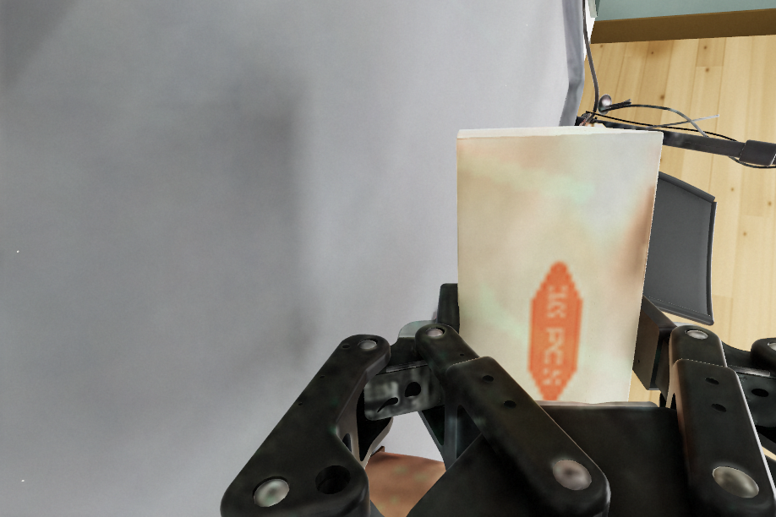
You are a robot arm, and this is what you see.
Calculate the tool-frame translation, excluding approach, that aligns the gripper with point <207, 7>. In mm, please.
left: 120 mm and up: 107 mm
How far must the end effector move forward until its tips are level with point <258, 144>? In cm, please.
2.4 cm
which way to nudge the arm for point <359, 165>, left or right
left
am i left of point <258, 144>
no
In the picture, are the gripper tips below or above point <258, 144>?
below
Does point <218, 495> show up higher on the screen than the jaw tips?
no
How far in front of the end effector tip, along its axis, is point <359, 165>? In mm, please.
88 mm
